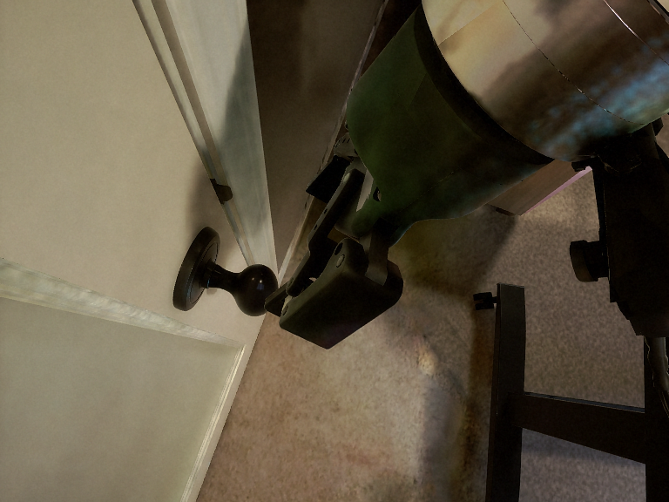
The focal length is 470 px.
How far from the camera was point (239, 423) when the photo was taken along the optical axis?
1182mm

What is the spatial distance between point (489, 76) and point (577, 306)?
1.376m

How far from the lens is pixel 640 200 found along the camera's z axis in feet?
0.543

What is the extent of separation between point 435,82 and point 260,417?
3.809 feet

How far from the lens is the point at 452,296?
1.305 meters

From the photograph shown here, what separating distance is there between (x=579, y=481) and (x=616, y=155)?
136.7 cm

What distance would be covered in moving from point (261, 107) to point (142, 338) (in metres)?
0.217

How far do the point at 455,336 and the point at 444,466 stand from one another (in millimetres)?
328

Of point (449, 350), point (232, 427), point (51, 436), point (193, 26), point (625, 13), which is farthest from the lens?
point (449, 350)

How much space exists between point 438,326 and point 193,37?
3.808ft

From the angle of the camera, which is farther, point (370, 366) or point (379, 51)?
point (379, 51)

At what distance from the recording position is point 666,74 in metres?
0.118

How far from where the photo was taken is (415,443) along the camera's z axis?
1212 millimetres

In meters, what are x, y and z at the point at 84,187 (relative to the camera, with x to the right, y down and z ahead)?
(-0.094, -0.024, 0.178)

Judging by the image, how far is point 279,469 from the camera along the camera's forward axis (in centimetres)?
116.8

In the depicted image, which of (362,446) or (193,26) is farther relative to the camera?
(362,446)

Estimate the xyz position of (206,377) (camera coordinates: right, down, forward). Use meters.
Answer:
(-0.193, 0.192, 0.718)

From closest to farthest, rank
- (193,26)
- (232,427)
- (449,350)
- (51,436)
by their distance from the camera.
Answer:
(193,26) < (51,436) < (232,427) < (449,350)

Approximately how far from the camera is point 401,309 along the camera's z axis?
4.210ft

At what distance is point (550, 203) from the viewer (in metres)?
1.395

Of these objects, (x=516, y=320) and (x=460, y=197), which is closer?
(x=460, y=197)

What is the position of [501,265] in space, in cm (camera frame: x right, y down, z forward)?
(47.0, 4.1, 133.8)

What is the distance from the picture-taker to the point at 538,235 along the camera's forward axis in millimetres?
1369
